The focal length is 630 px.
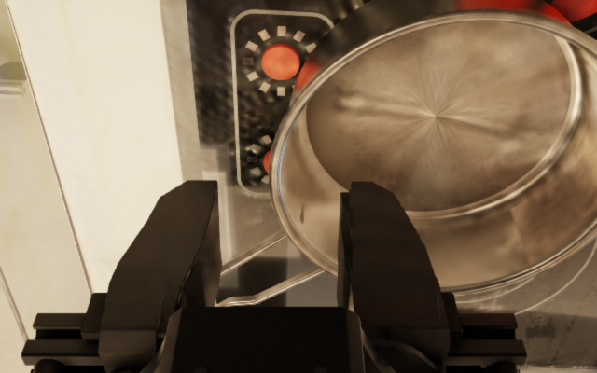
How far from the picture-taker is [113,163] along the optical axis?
21.5cm

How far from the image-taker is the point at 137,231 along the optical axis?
0.236 metres

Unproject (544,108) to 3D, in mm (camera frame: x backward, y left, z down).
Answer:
(-190, -74, -23)

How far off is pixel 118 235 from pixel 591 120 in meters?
0.167

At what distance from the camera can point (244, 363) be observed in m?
0.085

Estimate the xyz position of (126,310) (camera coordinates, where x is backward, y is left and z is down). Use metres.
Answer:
(-0.122, 0.033, 0.024)

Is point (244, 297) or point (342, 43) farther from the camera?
point (244, 297)

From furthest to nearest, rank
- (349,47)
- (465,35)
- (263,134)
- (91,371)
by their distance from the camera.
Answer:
(263,134) > (465,35) > (349,47) > (91,371)

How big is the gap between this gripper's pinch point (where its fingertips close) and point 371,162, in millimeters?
52

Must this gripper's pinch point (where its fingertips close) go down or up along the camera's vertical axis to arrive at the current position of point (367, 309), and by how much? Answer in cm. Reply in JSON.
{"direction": "down", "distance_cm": 1.7}

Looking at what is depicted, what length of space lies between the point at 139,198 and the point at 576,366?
203 millimetres

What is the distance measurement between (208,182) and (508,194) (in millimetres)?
108

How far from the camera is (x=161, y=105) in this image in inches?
7.84

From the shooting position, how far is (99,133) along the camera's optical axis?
0.678 ft

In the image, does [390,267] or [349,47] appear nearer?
[390,267]

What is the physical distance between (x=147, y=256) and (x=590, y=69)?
0.427ft

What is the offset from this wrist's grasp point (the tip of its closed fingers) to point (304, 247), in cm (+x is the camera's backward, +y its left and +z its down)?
(-2.3, -0.7, 1.2)

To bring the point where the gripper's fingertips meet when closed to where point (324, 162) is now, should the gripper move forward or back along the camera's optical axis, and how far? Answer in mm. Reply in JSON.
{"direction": "forward", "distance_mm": 41}

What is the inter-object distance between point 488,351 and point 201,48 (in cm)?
11.3

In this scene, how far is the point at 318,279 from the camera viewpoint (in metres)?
0.245

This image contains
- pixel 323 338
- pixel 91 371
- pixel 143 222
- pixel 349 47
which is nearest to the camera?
pixel 323 338

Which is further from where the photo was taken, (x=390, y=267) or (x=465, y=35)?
(x=465, y=35)

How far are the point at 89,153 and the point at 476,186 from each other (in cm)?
13.0

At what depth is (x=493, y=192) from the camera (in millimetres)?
212

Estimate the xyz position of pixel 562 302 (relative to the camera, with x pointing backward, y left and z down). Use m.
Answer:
(-0.252, -0.105, 0.046)

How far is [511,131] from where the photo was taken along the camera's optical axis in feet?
0.641

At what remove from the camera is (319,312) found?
91mm
